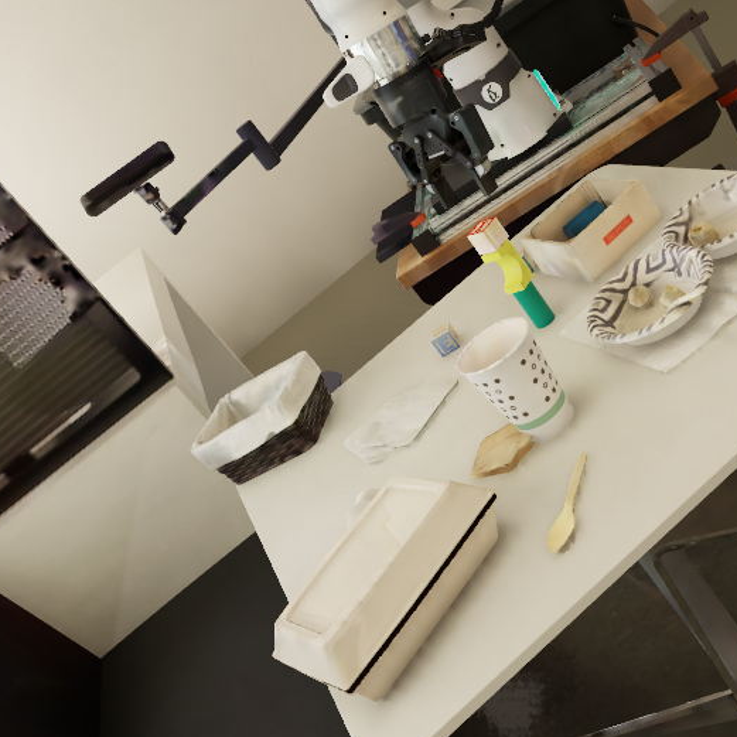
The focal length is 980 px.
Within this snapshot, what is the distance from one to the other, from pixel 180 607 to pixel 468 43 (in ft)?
3.958

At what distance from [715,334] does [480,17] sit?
812 mm

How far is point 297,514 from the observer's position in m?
1.259

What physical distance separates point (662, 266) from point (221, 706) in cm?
93.9

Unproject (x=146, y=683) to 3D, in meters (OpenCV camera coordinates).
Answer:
(-0.380, 0.540, 1.713)

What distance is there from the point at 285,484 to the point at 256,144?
74.4 cm

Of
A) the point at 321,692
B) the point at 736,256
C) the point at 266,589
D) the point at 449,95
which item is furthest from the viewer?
the point at 449,95

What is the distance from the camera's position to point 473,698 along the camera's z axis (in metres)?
0.794

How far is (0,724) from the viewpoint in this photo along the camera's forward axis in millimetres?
1494

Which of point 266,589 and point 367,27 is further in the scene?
point 266,589

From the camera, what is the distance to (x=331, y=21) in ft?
3.577

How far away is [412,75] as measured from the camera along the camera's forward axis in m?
1.097

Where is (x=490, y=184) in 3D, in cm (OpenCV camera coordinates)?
(14.3, -21.6, 114.1)

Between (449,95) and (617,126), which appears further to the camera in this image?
(449,95)

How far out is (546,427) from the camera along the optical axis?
100.8 centimetres

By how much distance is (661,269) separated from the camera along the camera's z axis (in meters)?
1.088

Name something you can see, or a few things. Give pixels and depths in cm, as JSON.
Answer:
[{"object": "paper cup", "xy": [536, 393], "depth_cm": 98.8}, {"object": "lined wicker basket", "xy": [253, 439], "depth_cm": 138.6}, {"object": "light brown chunk", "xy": [507, 449], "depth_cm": 102.2}, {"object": "beige container", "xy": [410, 586], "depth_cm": 86.5}]

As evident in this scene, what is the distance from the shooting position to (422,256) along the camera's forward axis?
170.3cm
